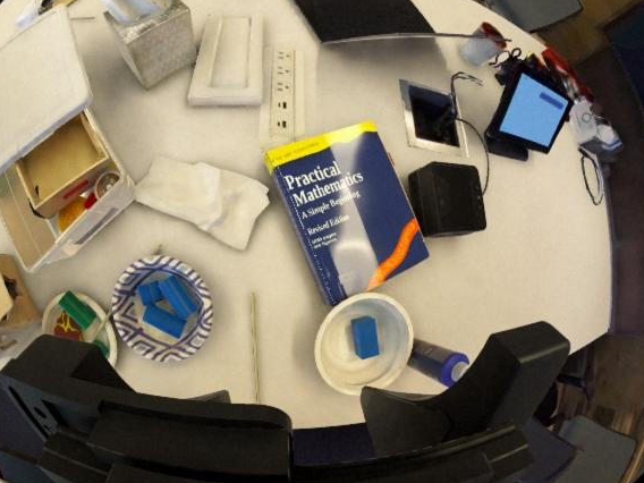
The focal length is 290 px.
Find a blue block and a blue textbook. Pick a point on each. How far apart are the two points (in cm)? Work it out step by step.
Blue block: at (363, 327), depth ≈ 41.0 cm
Blue textbook: at (345, 168), depth ≈ 42.2 cm
Offset across the image ≈ 23.7 cm
Depth offset = 42.2 - 41.0 = 1.2 cm
Straight-line distance = sqrt(offset across the image^2 + depth offset^2) = sqrt(23.7^2 + 1.2^2) = 23.7 cm
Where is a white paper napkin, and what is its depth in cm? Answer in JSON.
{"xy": [217, 197], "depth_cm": 40.2}
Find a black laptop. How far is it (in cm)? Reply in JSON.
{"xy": [384, 6], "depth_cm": 54.1}
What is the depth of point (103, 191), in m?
0.353
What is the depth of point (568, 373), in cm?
96.1
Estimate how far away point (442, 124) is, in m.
0.533
